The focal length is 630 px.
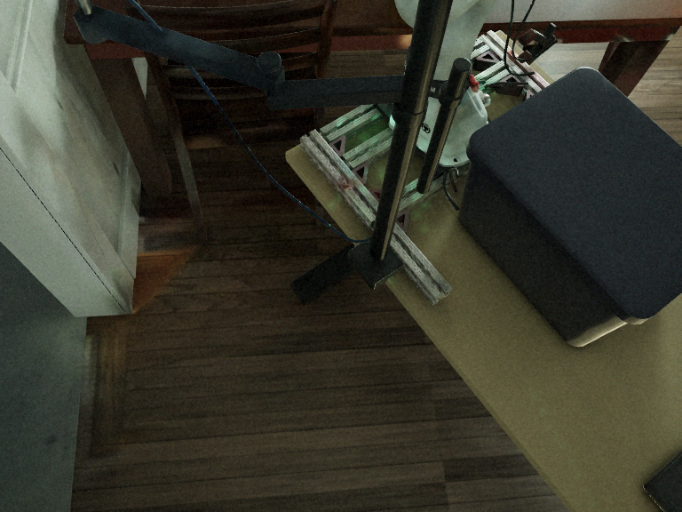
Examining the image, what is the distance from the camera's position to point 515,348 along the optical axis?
1.111 meters

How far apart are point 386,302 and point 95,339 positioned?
2.900 feet

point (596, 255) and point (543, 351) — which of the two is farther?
point (543, 351)

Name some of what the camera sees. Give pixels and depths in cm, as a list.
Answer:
- plastic tub (592, 152): 100.1 cm

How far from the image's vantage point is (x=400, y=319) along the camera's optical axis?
193.9 cm

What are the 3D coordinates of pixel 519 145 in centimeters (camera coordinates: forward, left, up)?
(100.1, -28.5, 17.7)

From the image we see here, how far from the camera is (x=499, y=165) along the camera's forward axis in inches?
38.71

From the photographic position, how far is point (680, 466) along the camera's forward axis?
1.015 meters

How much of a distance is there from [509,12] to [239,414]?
1277 millimetres

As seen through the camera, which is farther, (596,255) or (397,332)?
(397,332)

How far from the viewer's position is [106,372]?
1.818 metres

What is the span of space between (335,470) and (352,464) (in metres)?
0.052

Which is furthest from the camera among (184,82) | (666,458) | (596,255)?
(184,82)

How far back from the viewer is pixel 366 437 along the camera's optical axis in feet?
5.852

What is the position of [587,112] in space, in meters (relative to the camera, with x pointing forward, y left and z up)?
(1.035, -0.408, 0.237)

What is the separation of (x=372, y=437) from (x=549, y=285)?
0.907 meters

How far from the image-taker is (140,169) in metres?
1.915

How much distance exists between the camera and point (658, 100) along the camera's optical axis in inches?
93.10
